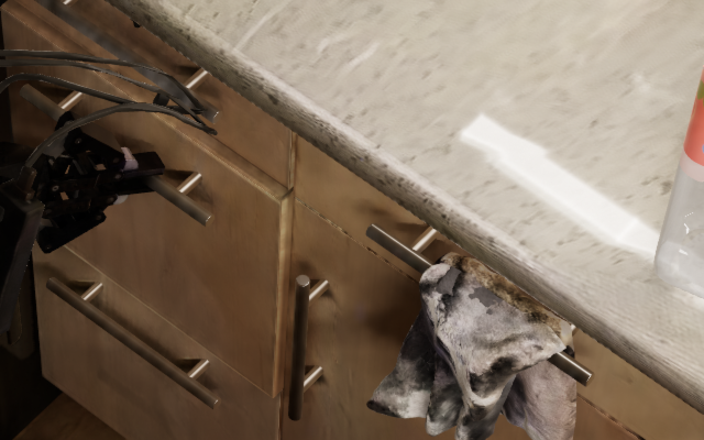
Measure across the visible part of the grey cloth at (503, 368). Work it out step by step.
True size ≈ 13.5 cm
Opposite edges: (410, 328), (576, 400)
Size in the image = sqrt((576 - 410)^2 + (400 - 328)^2) = 181 px
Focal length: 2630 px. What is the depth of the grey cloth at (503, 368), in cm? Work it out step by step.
Distance = focal length * true size / size in the image = 2630 * 13.5 / 181 = 196.2 cm
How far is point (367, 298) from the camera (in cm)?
209.1
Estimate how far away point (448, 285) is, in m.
1.91
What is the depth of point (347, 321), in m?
2.14
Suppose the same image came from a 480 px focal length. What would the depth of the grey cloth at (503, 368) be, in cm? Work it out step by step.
Distance = focal length * true size / size in the image = 480 * 13.5 / 181 = 35.8 cm
